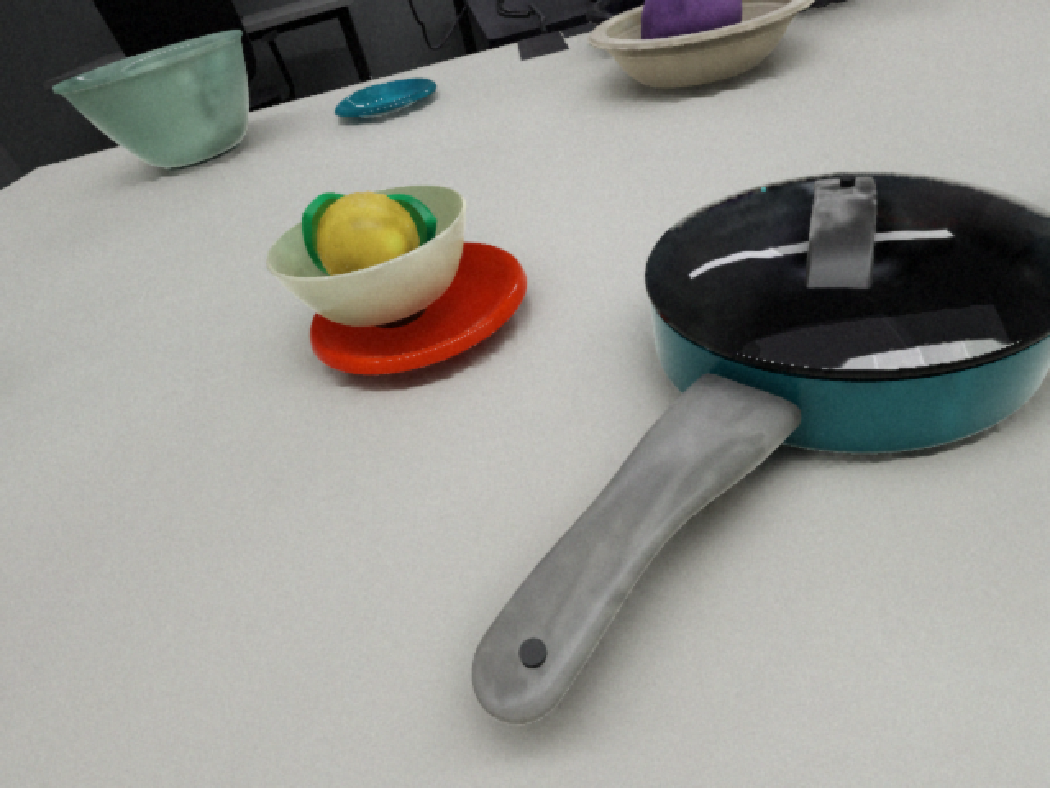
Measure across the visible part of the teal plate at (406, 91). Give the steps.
Physical size ≈ 9.8 cm
Opposite edges: (334, 111), (436, 85)
Apparent size = √((436 − 334)² + (111 − 85)²) = 105 px
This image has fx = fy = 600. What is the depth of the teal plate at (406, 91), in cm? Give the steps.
Depth = focal length × physical size ÷ apparent size = 600 × 9.8 ÷ 105 = 56.0 cm
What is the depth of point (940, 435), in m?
0.150
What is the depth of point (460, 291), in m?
0.268
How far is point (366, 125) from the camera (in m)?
0.549
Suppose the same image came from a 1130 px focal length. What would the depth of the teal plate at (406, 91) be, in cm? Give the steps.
Depth = focal length × physical size ÷ apparent size = 1130 × 9.8 ÷ 105 = 105.5 cm
